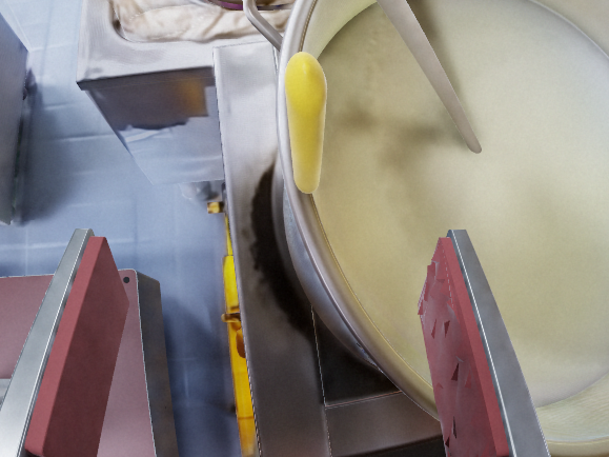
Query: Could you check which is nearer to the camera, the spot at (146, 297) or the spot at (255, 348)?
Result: the spot at (255, 348)
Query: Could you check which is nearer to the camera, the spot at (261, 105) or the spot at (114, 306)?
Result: the spot at (114, 306)
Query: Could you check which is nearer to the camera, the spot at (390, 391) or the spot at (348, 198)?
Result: the spot at (348, 198)
